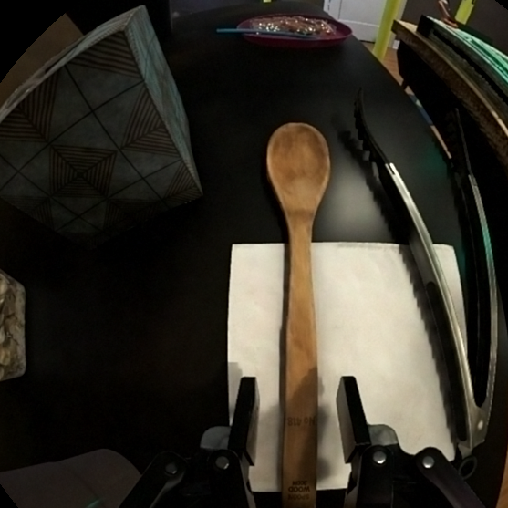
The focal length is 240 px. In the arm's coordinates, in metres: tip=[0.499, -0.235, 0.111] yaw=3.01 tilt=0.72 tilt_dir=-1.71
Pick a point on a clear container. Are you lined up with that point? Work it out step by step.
Clear container: pixel (15, 304)
Spot straight below the gripper: (296, 382)
Offset right in the picture ~ -0.269 m
Offset up in the picture ~ 0.032 m
Picture right, in the arm's axes = (cos(yaw), sin(yaw)) = (cos(3.01), sin(3.01)) = (-0.991, 0.131)
Picture up, in the arm's axes = (-sin(yaw), cos(yaw)) = (-0.131, -0.991)
Move = offset right * picture right + offset up * picture up = -0.269 * (-0.991, 0.131) + 0.032 * (-0.131, -0.991) = (0.262, -0.067) m
New position = tip + move = (0.499, -0.235) + (0.262, -0.067) = (0.761, -0.302) m
Distance to move = sqrt(0.262**2 + (-0.067)**2) = 0.270 m
Lined up (within 0.02 m)? 0.270 >= 0.02, so no
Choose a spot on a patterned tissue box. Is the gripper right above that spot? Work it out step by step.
Patterned tissue box: pixel (50, 151)
Spot straight below the gripper: (296, 382)
Offset right in the picture ~ -0.121 m
Offset up in the picture ~ 0.100 m
Picture right, in the arm's axes = (cos(yaw), sin(yaw)) = (cos(3.01), sin(3.01)) = (-0.991, 0.131)
Picture up, in the arm's axes = (-sin(yaw), cos(yaw)) = (-0.131, -0.991)
Move = offset right * picture right + offset up * picture up = -0.121 * (-0.991, 0.131) + 0.100 * (-0.131, -0.991) = (0.107, -0.115) m
New position = tip + move = (0.499, -0.235) + (0.107, -0.115) = (0.606, -0.350) m
Distance to move = sqrt(0.107**2 + (-0.115)**2) = 0.157 m
Lined up (within 0.02 m)? 0.157 >= 0.02, so no
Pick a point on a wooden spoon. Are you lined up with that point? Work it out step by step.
Wooden spoon: pixel (308, 148)
Spot straight below the gripper: (296, 382)
Offset right in the picture ~ 0.011 m
Offset up in the picture ~ 0.164 m
Picture right, in the arm's axes = (cos(yaw), sin(yaw)) = (cos(3.01), sin(3.01)) = (-0.991, 0.131)
Picture up, in the arm's axes = (-sin(yaw), cos(yaw)) = (-0.131, -0.991)
Move = offset right * picture right + offset up * picture up = 0.011 * (-0.991, 0.131) + 0.164 * (-0.131, -0.991) = (-0.032, -0.161) m
New position = tip + move = (0.499, -0.235) + (-0.032, -0.161) = (0.467, -0.396) m
Distance to move = sqrt((-0.032)**2 + (-0.161)**2) = 0.164 m
Lined up (within 0.02 m)? 0.164 >= 0.02, so no
